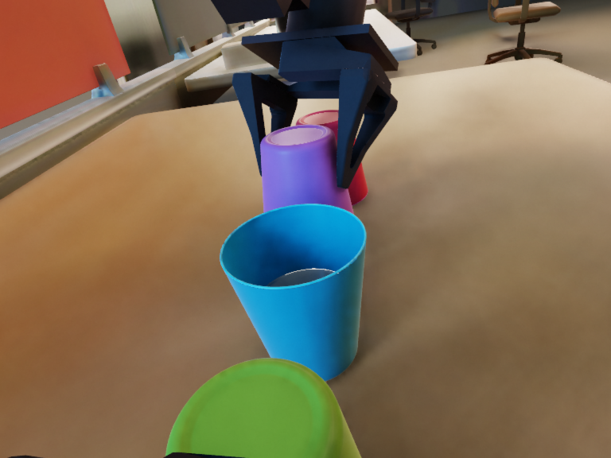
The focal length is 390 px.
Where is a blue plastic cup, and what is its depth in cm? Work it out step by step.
Position in the image: (306, 320)
Endpoints: (231, 285), (361, 295)
Size in pixels = √((361 − 231)² + (295 − 285)²) = 130 px
Actual size ≈ 6.7 cm
Distance = focal length × actual size / size in pixels = 390 × 6.7 / 130 = 20.1 cm
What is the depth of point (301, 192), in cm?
27.5
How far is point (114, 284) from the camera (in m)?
0.35
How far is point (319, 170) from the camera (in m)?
0.27
